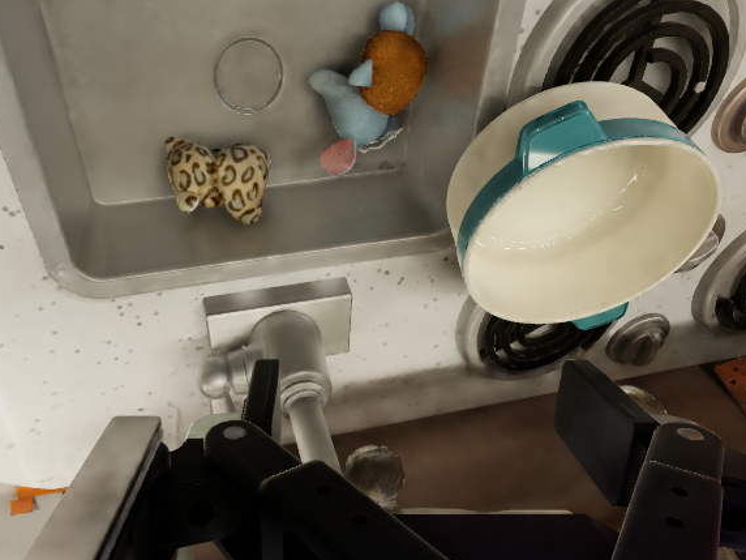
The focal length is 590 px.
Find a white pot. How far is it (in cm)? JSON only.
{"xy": [586, 196], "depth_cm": 34.7}
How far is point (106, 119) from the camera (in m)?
0.34
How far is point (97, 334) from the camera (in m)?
0.36
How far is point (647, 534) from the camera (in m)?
0.08
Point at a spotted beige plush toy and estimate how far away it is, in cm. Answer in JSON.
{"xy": [191, 162], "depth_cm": 34.2}
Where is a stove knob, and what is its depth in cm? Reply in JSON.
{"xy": [638, 355], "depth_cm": 48.0}
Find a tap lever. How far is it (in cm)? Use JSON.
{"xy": [215, 381], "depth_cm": 33.4}
